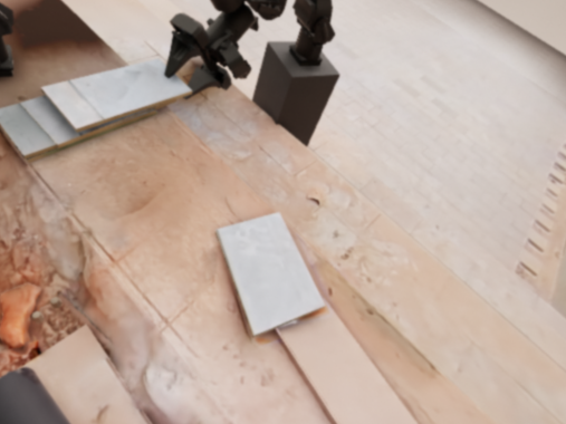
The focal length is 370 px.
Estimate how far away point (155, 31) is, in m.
1.049
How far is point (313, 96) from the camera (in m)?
0.937
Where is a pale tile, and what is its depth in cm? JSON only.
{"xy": [122, 85], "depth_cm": 60.9}
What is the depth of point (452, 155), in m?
2.244
